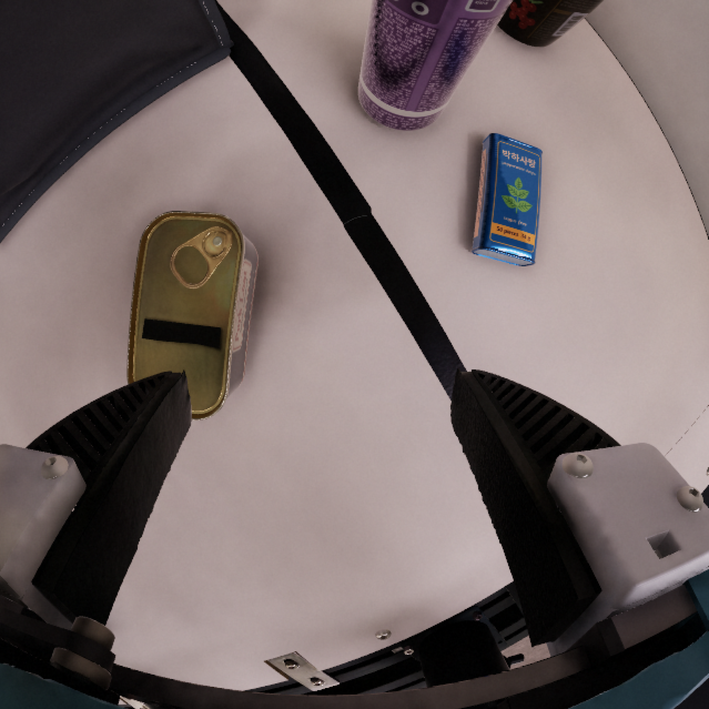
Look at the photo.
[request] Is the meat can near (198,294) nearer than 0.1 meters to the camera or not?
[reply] no
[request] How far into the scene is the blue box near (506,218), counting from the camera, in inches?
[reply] ~7.5 inches
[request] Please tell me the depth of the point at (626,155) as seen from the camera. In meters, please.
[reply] ~0.212 meters
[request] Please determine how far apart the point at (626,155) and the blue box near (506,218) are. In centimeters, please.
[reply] ~16.1 centimeters
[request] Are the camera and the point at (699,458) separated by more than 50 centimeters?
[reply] no
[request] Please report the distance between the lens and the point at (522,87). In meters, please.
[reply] ~0.201 meters
